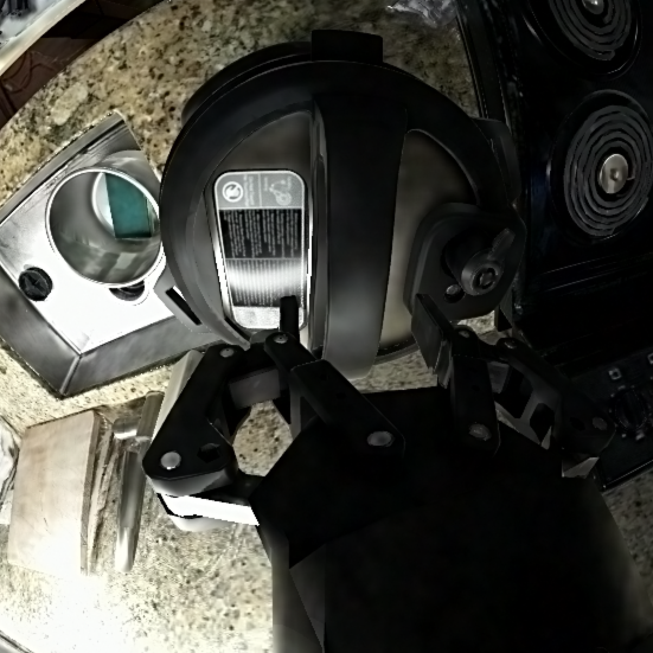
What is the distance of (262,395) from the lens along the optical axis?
0.120m

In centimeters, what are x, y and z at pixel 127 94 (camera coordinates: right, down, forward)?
(-21.4, -26.7, 28.9)

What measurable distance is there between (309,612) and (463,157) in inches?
7.69

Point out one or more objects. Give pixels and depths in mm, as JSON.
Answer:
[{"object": "wooden cutting board", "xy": [45, 467], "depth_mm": 583}, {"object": "black sink stopper", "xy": [38, 288], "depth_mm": 571}, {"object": "burner knob", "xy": [626, 407], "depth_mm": 293}]

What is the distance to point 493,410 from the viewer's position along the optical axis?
0.085 meters

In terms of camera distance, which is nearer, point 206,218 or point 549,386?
point 549,386

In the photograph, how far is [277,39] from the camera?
27.9cm

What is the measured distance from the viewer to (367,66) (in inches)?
5.45

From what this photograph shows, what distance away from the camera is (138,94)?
292mm

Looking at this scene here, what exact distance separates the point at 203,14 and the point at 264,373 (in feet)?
1.243

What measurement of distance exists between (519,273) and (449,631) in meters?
0.488

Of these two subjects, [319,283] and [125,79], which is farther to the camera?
[125,79]

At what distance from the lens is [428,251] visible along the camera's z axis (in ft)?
0.608

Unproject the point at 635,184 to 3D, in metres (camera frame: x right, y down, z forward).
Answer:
(0.429, -0.205, 0.326)

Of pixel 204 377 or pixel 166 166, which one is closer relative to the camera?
pixel 204 377

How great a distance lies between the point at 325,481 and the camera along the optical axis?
0.073m

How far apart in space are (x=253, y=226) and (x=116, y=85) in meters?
0.305

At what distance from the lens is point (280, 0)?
248mm
